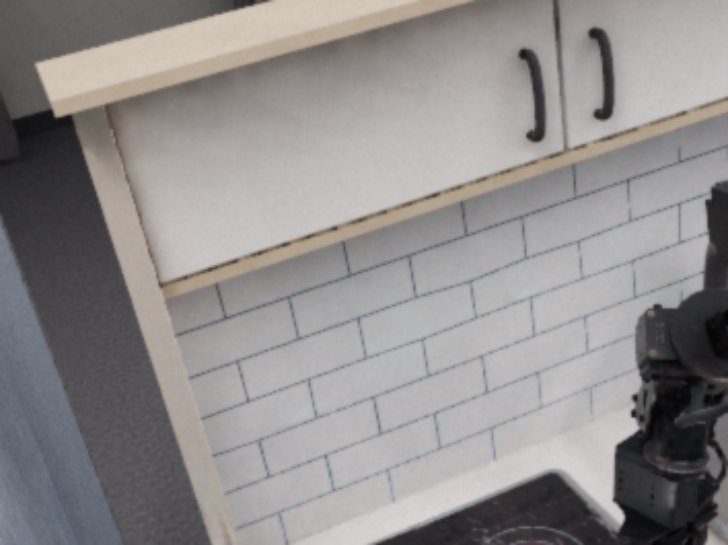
how far apart the surface at x=25, y=410 and the surface at x=147, y=276 -> 30.2 cm.
how far apart the surface at x=443, y=434 and the surface at x=585, y=453 -> 12.9 cm.
how far apart the surface at x=177, y=486 and the surface at x=348, y=469 -> 121.2 cm.
does the camera sit more than 100 cm from the surface at x=362, y=471
Write 1 for yes and 0 for no. -> 0
the depth at the surface at x=25, y=410? -> 77.5 cm.
